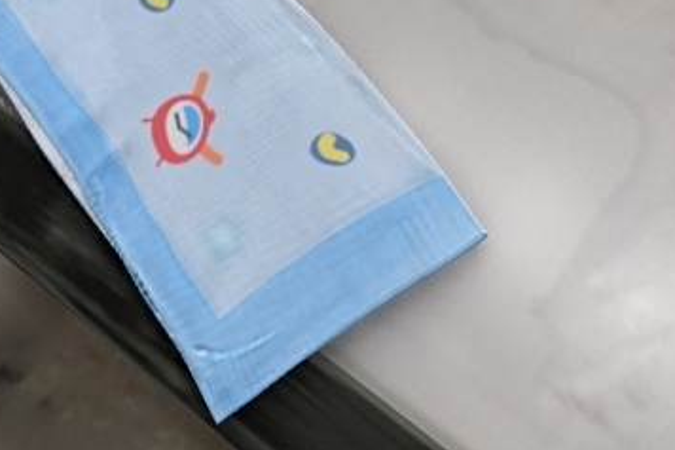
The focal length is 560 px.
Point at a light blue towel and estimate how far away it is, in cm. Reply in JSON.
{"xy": [251, 183], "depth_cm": 22.4}
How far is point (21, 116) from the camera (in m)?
0.246
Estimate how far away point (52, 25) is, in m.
0.252
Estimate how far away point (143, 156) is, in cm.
22.9
